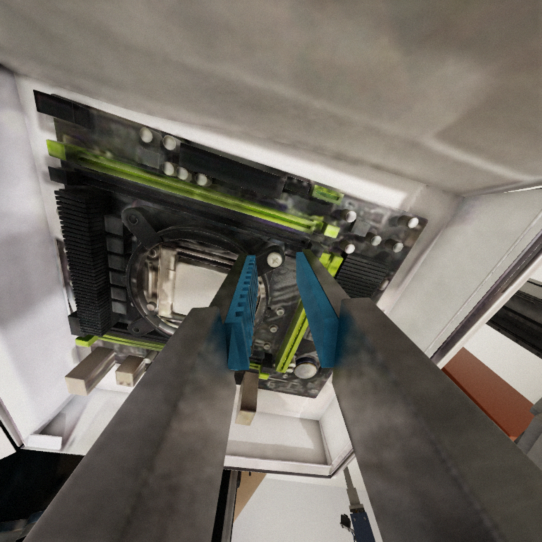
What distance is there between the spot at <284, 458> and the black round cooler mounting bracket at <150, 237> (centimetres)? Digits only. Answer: 22.4
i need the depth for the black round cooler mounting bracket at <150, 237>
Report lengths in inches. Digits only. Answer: 3.9
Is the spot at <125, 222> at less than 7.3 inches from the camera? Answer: yes
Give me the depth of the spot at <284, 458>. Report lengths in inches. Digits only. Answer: 6.8
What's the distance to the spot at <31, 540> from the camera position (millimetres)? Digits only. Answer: 13
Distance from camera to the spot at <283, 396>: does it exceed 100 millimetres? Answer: yes
